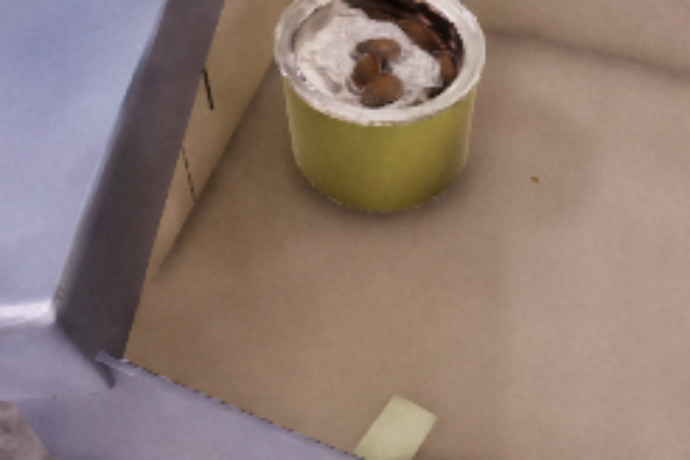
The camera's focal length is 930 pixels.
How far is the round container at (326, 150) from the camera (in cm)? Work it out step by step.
Real size ≈ 7.7 cm
Edge pixels: (283, 91), (476, 91)
Size in the image = 476 - 283 = 193 px
Distance = focal length * real size / size in the image = 930 * 7.7 / 193 = 37.1 cm
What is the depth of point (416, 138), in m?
0.36
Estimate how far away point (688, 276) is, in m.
0.40
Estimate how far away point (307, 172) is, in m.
0.40
